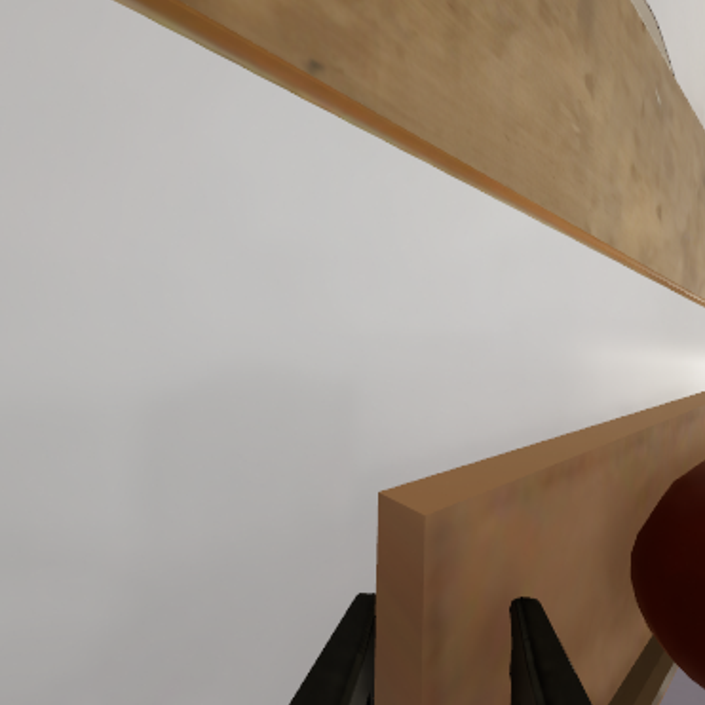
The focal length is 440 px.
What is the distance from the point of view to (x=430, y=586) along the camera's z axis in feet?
0.243

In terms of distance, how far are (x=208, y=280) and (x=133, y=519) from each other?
51mm

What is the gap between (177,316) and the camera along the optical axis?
0.102m

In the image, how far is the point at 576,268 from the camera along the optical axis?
196 millimetres

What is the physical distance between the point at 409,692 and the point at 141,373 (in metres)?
0.077

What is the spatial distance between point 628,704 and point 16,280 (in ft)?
0.565

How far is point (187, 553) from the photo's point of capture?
0.352ft

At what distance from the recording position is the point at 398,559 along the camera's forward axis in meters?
0.078

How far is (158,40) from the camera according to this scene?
0.096m

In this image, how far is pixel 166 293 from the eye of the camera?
0.101 metres

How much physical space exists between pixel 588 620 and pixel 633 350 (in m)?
0.185

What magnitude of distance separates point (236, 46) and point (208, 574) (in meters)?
0.122

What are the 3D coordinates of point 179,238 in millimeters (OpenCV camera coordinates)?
(-34, -26, 101)

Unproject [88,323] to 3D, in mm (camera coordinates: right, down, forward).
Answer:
(-47, -7, 94)

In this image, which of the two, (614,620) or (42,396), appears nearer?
(42,396)

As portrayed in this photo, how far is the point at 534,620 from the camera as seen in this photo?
76 mm

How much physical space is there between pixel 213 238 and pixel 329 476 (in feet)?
0.222

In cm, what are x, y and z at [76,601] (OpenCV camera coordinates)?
(-4.8, 4.5, 9.7)

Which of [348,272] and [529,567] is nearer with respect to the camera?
[529,567]

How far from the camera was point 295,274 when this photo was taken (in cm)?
11.6
